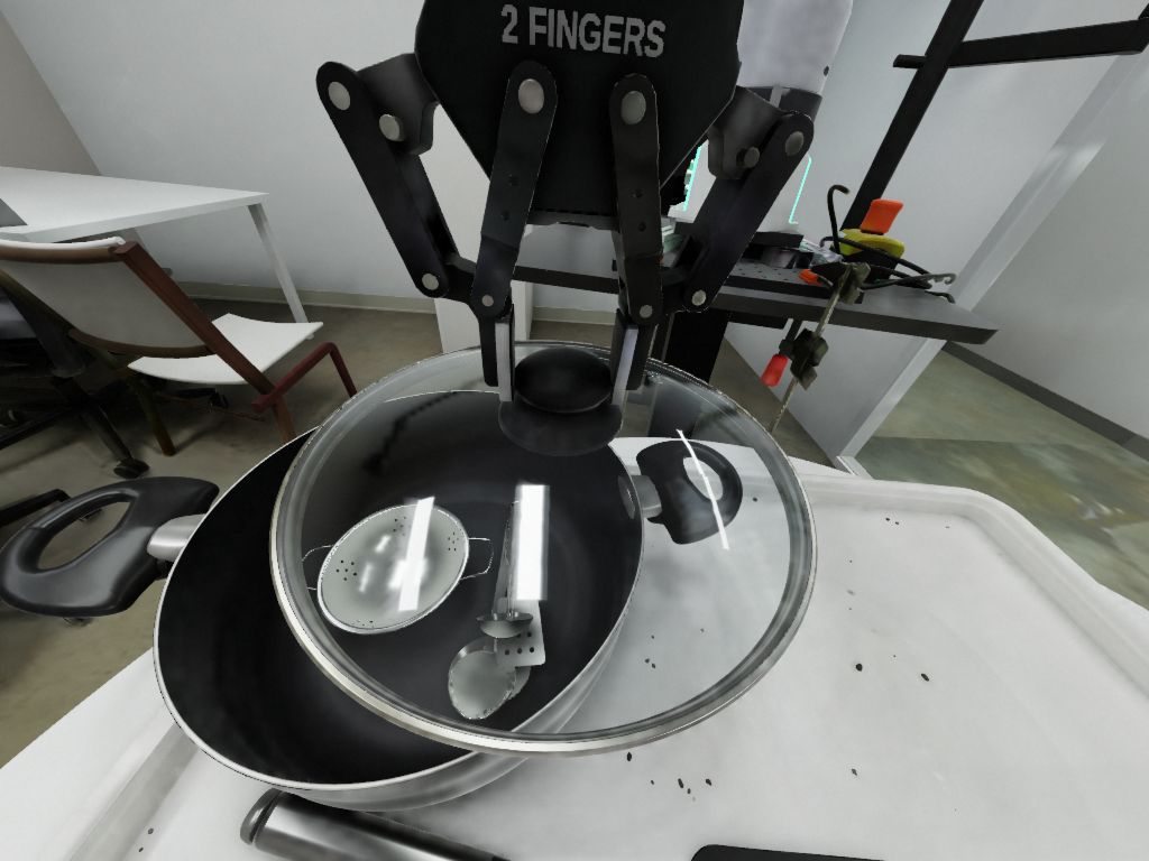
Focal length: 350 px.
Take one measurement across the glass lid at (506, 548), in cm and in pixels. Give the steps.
True size ≈ 20.9 cm
Endpoints: (269, 548), (817, 548)
Size in the image = 817 - 269 = 548 px
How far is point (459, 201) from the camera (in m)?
1.497
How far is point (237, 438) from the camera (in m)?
1.368
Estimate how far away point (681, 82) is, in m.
0.093
